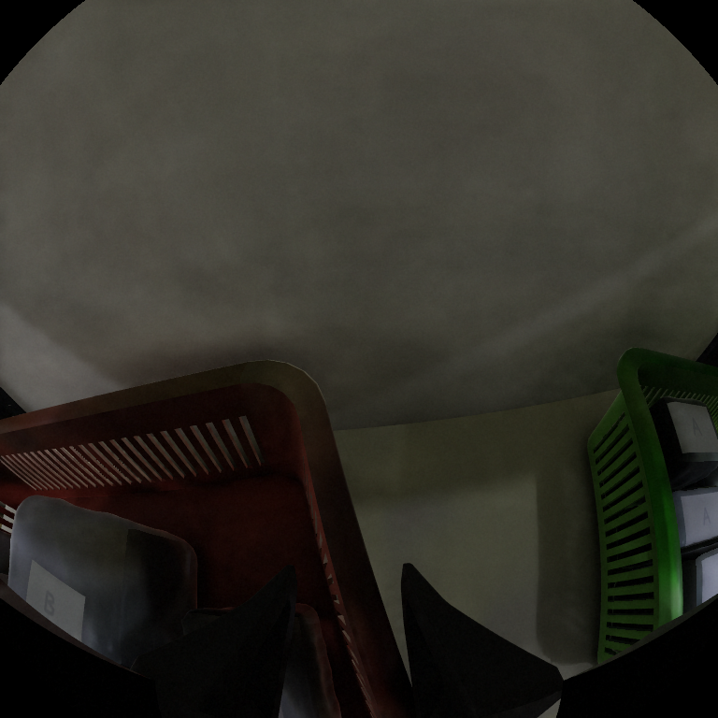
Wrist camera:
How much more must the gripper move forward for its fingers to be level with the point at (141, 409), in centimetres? 4.5 cm forward.
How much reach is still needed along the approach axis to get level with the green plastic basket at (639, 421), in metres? Still 0.035 m.
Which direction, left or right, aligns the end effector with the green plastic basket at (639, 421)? Right, judging by the image.
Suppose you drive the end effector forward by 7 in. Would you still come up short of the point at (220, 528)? Nope
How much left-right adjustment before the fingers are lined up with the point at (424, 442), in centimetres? About 5.4 cm to the right, I think.
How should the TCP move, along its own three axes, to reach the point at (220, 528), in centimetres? Go 9.0 cm to the left, 4.0 cm down and 7.0 cm forward.
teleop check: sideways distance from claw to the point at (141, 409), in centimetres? Roughly 11.3 cm to the left.
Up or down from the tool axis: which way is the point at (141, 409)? In the gripper frame, pointing straight at the point at (141, 409) requires the gripper to move up.
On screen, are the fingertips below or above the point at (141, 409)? In the photo, the fingertips are below the point at (141, 409).
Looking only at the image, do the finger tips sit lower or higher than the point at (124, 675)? The finger tips are higher in the image.
